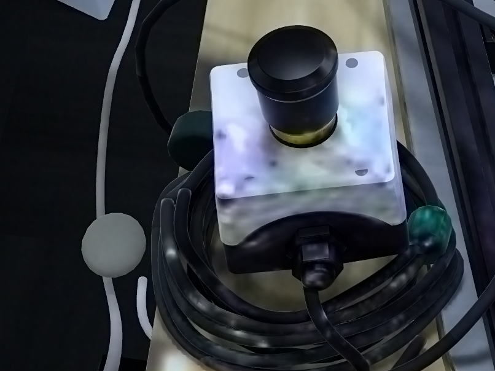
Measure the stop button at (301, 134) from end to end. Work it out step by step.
Actual span ≈ 11.4 cm
Opposite edges: (288, 25), (321, 290)
Apparent span = sqrt((321 - 288)^2 + (290 - 25)^2) = 267 px
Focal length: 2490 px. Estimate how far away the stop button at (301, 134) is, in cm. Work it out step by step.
Distance from the camera = focal length * actual span / apparent span = 2490 * 11.4 / 267 = 106.3 cm
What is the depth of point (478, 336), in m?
1.094
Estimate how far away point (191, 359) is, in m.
1.083
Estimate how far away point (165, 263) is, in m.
1.090
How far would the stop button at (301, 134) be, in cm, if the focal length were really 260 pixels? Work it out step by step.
Distance from the camera = focal length * actual span / apparent span = 260 * 11.4 / 267 = 11.1 cm
